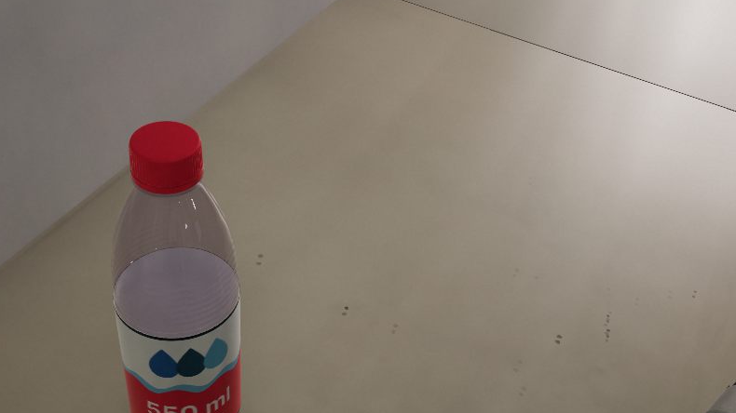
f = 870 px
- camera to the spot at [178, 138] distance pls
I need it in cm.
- 38.4 centimetres
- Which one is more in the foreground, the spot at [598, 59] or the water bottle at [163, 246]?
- the water bottle at [163, 246]
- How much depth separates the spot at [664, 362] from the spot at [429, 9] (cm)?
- 35.1 centimetres
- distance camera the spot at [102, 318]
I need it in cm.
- 59.9 centimetres
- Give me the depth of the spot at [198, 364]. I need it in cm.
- 44.1 centimetres
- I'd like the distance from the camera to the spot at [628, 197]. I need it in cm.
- 74.9 centimetres
